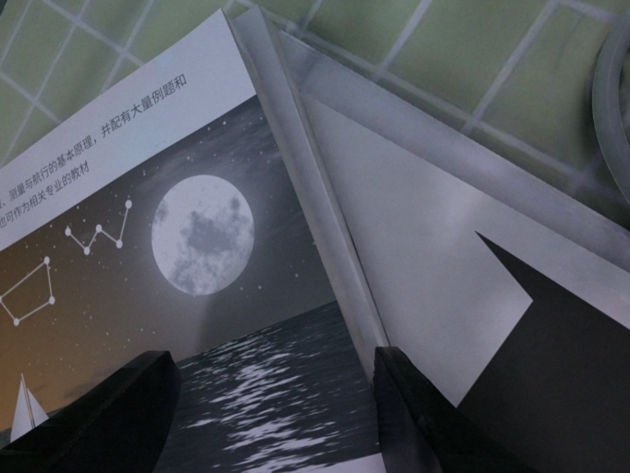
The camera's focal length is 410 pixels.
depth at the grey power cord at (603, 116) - 0.116m
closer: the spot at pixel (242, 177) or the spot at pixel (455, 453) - The spot at pixel (455, 453)
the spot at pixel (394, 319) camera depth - 0.136m
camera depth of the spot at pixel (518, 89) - 0.136m
